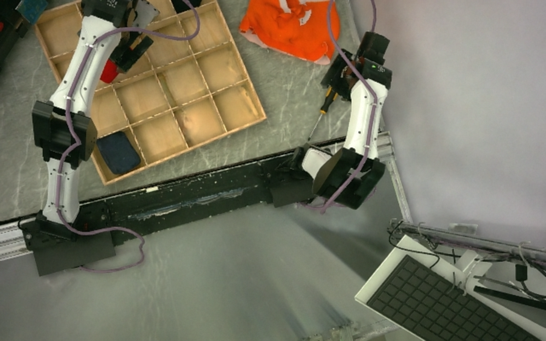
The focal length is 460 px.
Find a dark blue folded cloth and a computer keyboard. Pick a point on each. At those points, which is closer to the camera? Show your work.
Dark blue folded cloth: at (124, 158), depth ≈ 113.7 cm
Computer keyboard: at (420, 312), depth ≈ 97.7 cm
Comparison: 97.7 < 113.7
Closer to the camera: computer keyboard
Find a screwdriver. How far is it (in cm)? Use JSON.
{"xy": [328, 100], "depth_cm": 128.2}
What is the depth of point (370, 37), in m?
1.000
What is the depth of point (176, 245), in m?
1.198
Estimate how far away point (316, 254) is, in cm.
128.3
